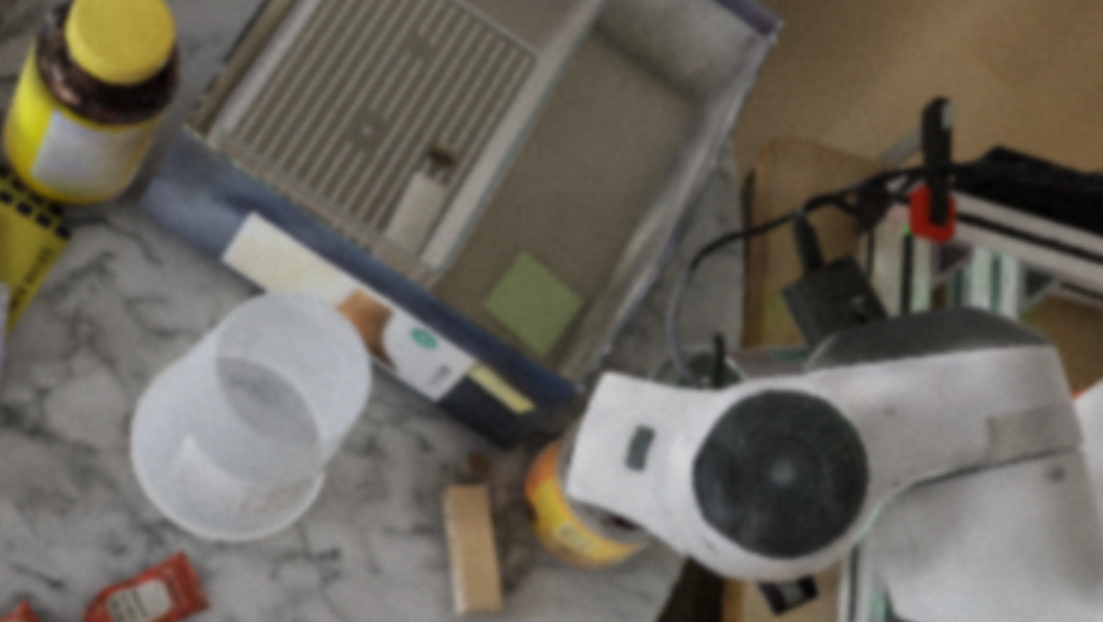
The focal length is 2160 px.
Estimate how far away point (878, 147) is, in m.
2.460
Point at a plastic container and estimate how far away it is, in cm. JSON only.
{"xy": [370, 114], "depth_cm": 136.0}
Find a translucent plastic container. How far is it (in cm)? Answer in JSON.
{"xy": [292, 391], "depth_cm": 113.1}
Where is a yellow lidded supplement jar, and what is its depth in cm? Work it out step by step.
Pixel: (60, 108)
Edges: (21, 79), (150, 140)
Size in pixels = sqrt((150 - 21)**2 + (140 - 79)**2) = 143 px
Real size ~ 7.8 cm
Depth = focal length * real size / size in pixels = 2160 * 7.8 / 143 = 117.8 cm
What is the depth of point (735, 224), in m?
1.438
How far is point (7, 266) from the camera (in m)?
1.243
